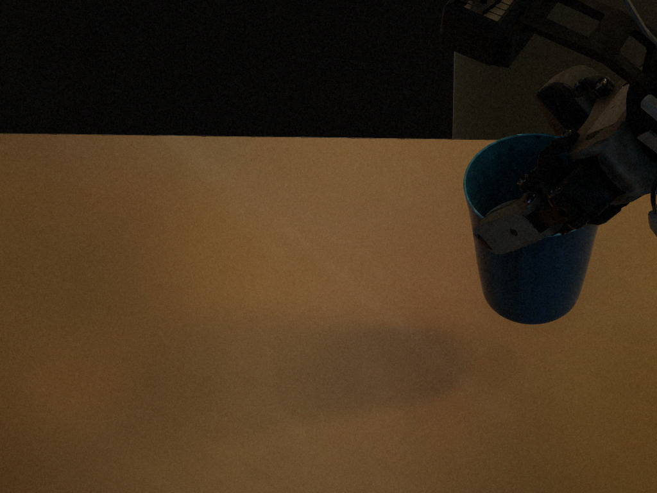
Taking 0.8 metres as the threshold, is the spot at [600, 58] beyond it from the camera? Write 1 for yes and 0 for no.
1
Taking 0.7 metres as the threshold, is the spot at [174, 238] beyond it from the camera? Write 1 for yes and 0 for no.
1
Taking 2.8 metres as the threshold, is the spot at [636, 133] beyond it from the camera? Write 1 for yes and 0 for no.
0
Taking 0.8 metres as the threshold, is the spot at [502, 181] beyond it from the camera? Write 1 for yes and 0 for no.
1
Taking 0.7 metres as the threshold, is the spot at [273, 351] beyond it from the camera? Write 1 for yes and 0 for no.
1
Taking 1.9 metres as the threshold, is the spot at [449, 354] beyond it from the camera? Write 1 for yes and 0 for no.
0
